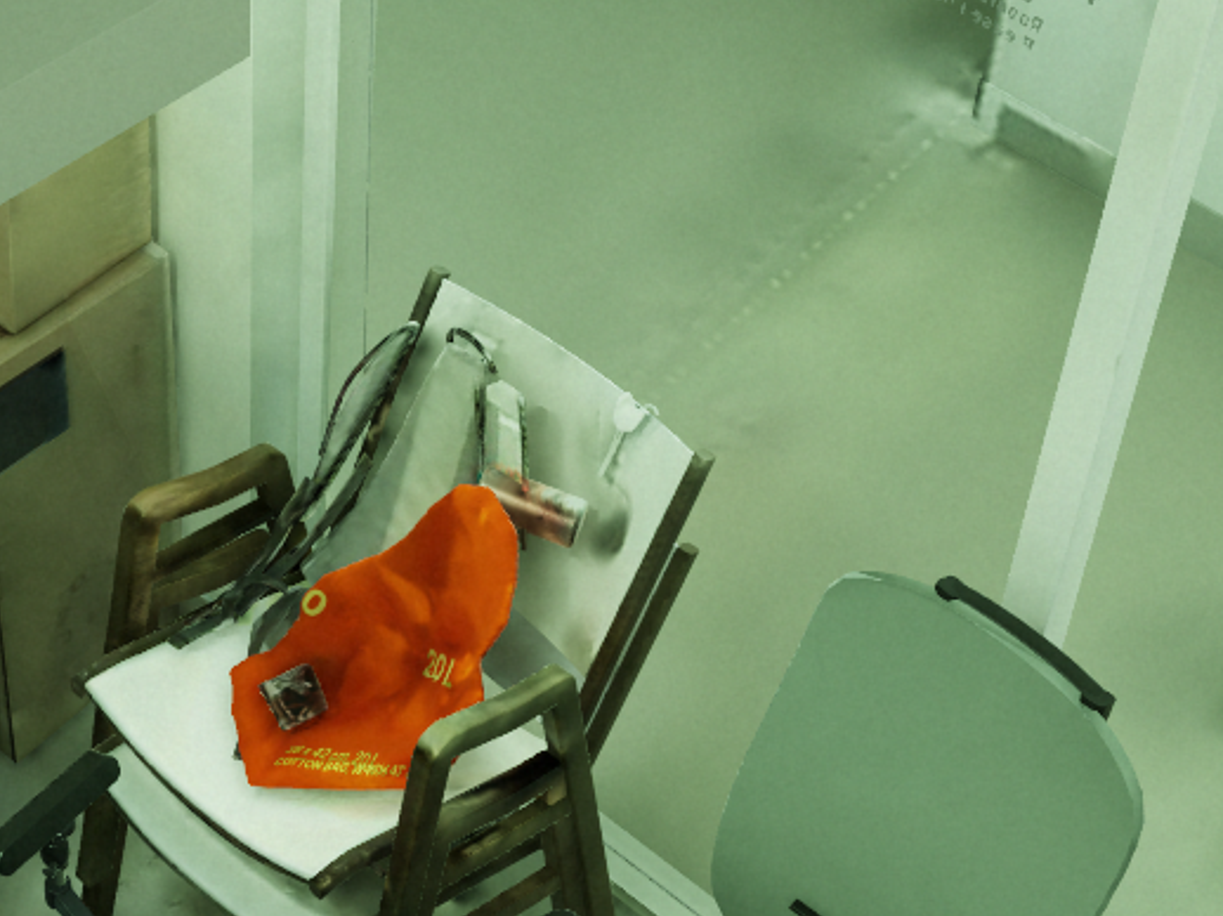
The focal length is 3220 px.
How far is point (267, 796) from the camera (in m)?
3.84
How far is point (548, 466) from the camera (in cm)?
395.1
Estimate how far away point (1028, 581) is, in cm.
349.3
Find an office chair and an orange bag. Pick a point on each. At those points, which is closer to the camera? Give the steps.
Office chair: pixel (988, 754), depth ≈ 340.6 cm
Orange bag: pixel (407, 655), depth ≈ 389.7 cm
Depths: 340.6 < 389.7
Closer to the camera: office chair
